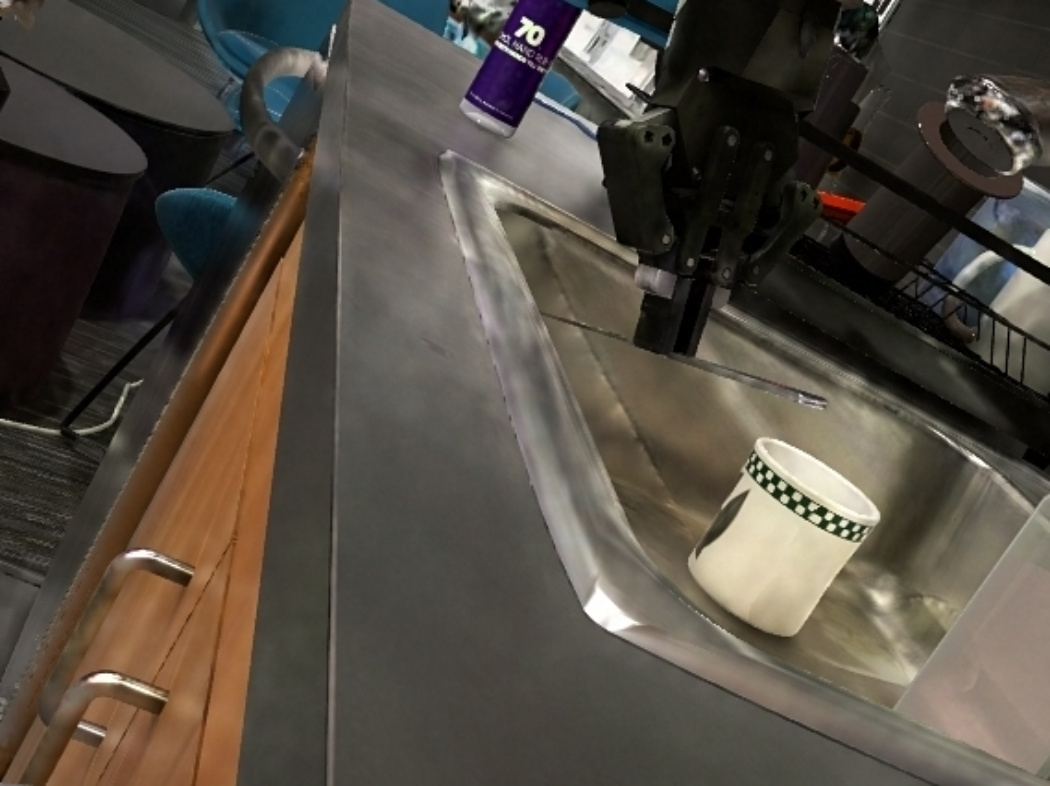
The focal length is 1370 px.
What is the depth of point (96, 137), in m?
2.19
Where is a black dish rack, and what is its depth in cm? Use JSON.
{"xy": [1006, 253], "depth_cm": 88.6}
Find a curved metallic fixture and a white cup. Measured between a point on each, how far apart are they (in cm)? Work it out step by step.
Curved metallic fixture: at (982, 106), depth ≈ 61.6 cm
White cup: at (761, 519), depth ≈ 75.4 cm
Gap in the image plane ≈ 21.9 cm
Depth gap = 75.4 - 61.6 = 13.8 cm
Total distance = √(gap in the image plane² + depth gap²) = √(21.9² + 13.8²) = 25.9 cm
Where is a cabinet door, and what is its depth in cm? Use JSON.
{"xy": [170, 722], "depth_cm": 51.4}
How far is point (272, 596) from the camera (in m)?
0.31
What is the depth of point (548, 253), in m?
0.81
